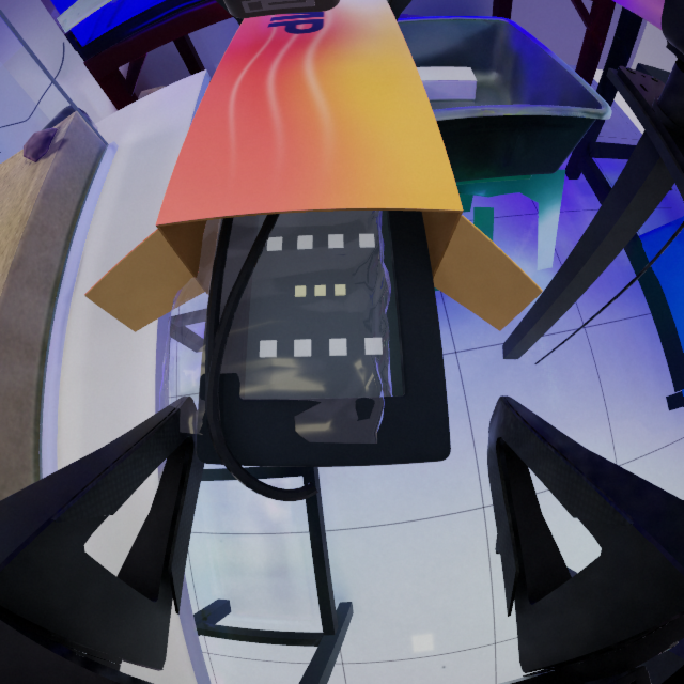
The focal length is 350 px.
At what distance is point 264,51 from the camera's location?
0.346 feet

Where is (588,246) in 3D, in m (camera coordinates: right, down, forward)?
(0.348, -0.135, 0.405)

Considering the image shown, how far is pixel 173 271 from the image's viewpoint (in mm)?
95

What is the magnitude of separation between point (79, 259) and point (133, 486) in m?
0.28

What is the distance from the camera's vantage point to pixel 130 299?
0.297 feet

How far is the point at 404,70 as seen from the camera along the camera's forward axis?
9.9 centimetres

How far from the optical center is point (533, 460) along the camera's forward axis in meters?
0.07

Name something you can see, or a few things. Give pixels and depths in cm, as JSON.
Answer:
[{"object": "black led light fixture", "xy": [407, 262], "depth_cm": 10.4}]

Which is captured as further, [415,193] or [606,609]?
[415,193]

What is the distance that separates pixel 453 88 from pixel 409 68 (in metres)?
0.67

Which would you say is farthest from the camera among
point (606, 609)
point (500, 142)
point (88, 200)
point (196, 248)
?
point (500, 142)

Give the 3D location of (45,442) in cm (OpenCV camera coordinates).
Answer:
(-21.5, 7.3, 18.7)

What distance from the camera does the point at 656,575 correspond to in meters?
0.03

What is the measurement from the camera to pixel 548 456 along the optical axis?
0.215 feet

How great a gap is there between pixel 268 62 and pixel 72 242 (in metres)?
0.26

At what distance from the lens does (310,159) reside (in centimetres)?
8.2

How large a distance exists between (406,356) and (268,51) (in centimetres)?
12.8

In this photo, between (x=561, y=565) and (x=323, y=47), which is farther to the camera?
(x=323, y=47)
